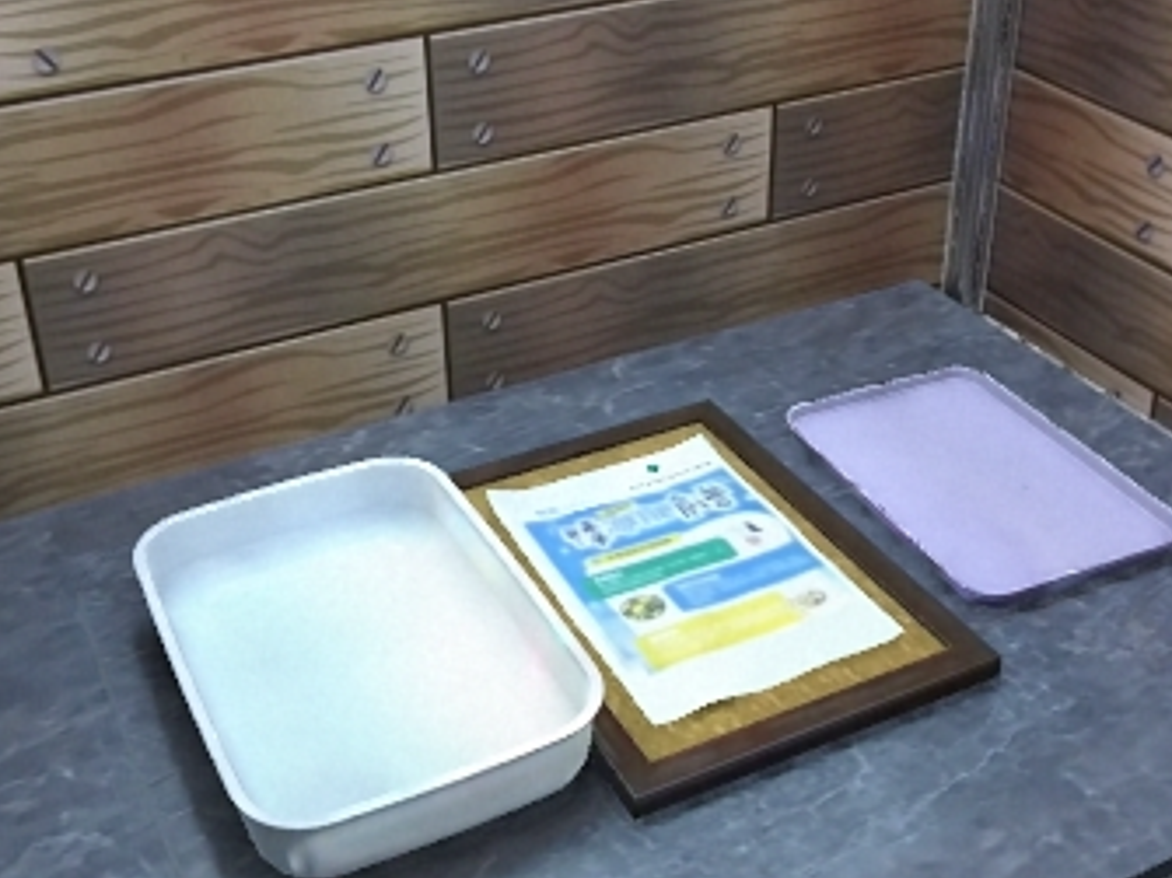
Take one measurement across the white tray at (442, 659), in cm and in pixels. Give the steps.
True size ≈ 25.1 cm
Opposite edges: (196, 721), (535, 586)
Apparent size = √((535 - 196)² + (721 - 586)²) = 365 px
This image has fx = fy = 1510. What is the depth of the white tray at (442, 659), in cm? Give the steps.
Depth = focal length × true size / apparent size = 1510 × 25.1 / 365 = 103.8 cm
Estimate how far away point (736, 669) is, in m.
1.08
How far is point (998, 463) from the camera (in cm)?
132.5
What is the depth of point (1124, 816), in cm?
97.9
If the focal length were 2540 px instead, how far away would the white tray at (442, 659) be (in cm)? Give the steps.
Depth = focal length × true size / apparent size = 2540 × 25.1 / 365 = 174.7 cm
